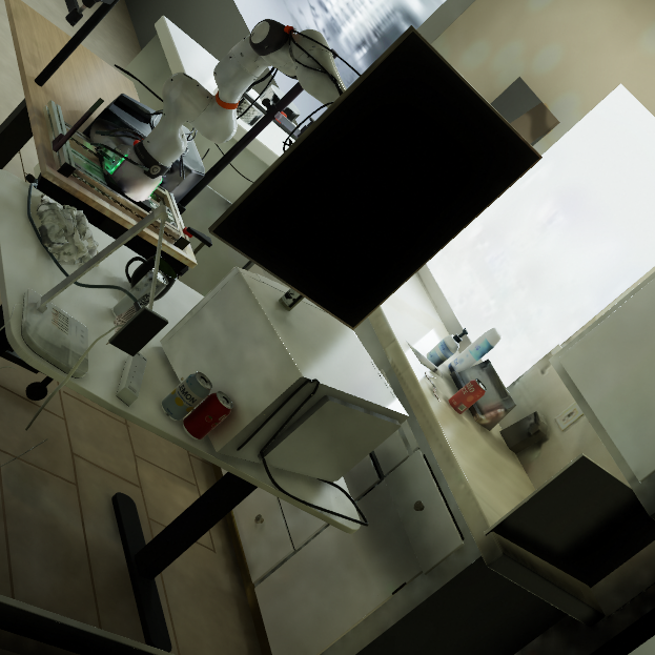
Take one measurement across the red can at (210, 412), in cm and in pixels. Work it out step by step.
Actual span ≈ 13.2 cm
Endpoints: (187, 434), (227, 396)
Apparent span = sqrt((227 - 187)^2 + (434 - 396)^2) = 55 px
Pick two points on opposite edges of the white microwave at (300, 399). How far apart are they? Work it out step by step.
Actual span ≈ 63.5 cm
Endpoints: (177, 323), (377, 446)
Apparent span = sqrt((377 - 177)^2 + (446 - 323)^2) = 235 px
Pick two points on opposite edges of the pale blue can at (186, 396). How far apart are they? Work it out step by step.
Actual span ≈ 13.3 cm
Endpoints: (166, 415), (207, 377)
Apparent span = sqrt((207 - 166)^2 + (415 - 377)^2) = 56 px
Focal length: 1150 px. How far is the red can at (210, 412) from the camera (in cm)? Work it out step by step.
Depth = focal length * actual span / apparent span = 1150 * 13.2 / 55 = 276.0 cm
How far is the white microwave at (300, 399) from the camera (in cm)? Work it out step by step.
Depth = focal length * actual span / apparent span = 1150 * 63.5 / 235 = 310.7 cm
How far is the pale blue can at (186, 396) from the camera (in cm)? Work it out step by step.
Depth = focal length * actual span / apparent span = 1150 * 13.3 / 56 = 273.1 cm
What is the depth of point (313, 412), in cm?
283.0
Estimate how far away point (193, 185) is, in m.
3.848
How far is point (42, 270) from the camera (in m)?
2.815
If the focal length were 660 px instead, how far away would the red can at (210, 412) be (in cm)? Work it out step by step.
Depth = focal length * actual span / apparent span = 660 * 13.2 / 55 = 158.4 cm
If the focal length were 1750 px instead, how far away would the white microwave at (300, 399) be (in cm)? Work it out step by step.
Depth = focal length * actual span / apparent span = 1750 * 63.5 / 235 = 472.9 cm
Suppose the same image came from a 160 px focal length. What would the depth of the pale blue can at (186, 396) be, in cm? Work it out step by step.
Depth = focal length * actual span / apparent span = 160 * 13.3 / 56 = 38.0 cm
